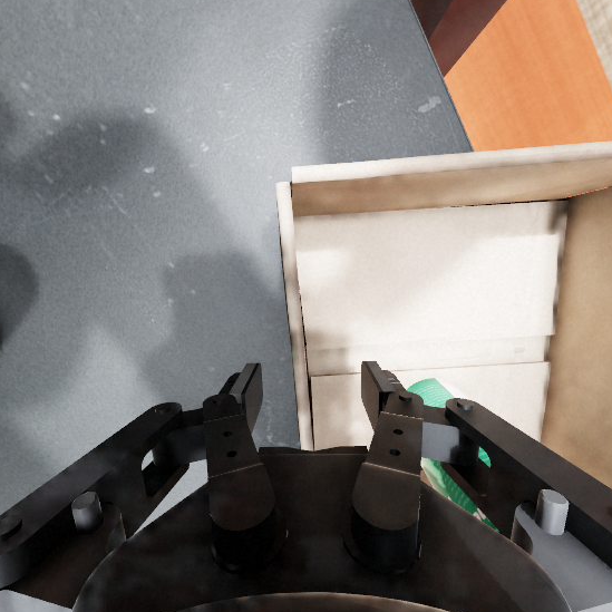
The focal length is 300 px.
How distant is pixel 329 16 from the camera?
0.630 feet

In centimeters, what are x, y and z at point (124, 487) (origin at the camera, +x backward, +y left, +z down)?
(-7.7, 5.0, 5.0)

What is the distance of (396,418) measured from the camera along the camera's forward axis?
8.5 centimetres

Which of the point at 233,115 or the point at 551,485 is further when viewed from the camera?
the point at 233,115

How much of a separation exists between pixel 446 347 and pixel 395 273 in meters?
0.07

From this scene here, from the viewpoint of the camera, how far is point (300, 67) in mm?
196

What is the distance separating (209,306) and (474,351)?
0.20m

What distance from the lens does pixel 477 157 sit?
115 millimetres

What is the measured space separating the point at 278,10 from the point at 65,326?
0.26 metres

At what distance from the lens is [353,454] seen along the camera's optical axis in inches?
3.12

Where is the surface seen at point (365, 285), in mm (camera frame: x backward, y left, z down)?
(-206, -40, -12)

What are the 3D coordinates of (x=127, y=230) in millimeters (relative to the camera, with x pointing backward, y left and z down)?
(-212, 126, -52)

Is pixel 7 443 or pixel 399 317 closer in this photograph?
pixel 399 317

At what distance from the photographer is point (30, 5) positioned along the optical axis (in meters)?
0.19

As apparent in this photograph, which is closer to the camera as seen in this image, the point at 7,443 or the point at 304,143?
the point at 304,143

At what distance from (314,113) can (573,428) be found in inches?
10.81

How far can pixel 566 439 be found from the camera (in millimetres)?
209

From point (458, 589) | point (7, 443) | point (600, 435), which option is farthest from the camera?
point (7, 443)

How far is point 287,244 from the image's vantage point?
0.384ft

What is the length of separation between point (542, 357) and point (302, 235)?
200 mm

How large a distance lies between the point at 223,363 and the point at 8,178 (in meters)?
0.19

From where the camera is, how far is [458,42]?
19.19 inches

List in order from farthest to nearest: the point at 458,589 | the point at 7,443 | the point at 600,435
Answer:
the point at 7,443
the point at 600,435
the point at 458,589
